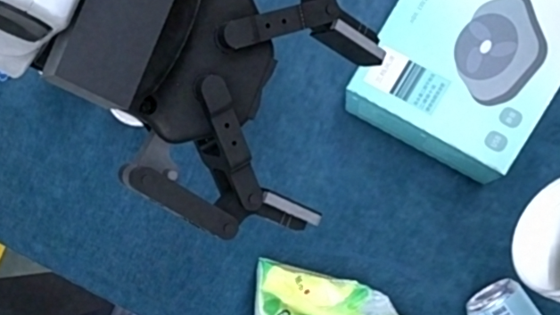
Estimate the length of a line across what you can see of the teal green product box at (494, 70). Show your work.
Real span ≈ 15.9 cm
Edge pixels: (393, 9), (549, 103)
Apparent span = √((549 − 393)² + (103 − 9)²) = 182 px
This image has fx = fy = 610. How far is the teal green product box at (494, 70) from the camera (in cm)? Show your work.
Depth = focal length × real span ÷ apparent span = 610 × 15.9 ÷ 182 = 53.3 cm
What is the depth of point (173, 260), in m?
0.682
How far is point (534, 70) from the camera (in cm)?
53.6
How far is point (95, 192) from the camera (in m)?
0.703
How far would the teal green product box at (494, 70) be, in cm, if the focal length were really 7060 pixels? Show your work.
Depth = focal length × real span ÷ apparent span = 7060 × 15.9 ÷ 182 = 616.8 cm
